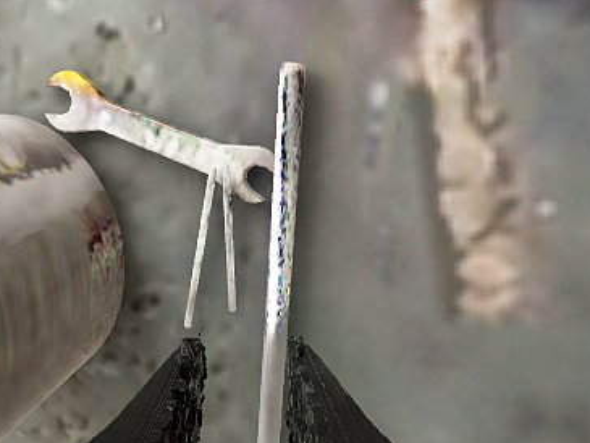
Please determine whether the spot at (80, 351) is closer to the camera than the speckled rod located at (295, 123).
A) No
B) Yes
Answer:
A) No
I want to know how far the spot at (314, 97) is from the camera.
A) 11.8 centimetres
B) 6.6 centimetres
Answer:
A) 11.8 centimetres
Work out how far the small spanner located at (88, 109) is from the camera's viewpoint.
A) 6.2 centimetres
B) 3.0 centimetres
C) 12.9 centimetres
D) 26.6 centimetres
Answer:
C) 12.9 centimetres
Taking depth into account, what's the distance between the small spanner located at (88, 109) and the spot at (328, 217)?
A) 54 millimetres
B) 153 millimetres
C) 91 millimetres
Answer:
C) 91 millimetres
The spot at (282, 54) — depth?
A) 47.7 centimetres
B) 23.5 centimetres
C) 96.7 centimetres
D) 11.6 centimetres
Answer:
D) 11.6 centimetres
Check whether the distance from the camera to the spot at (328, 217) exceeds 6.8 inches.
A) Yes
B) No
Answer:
B) No
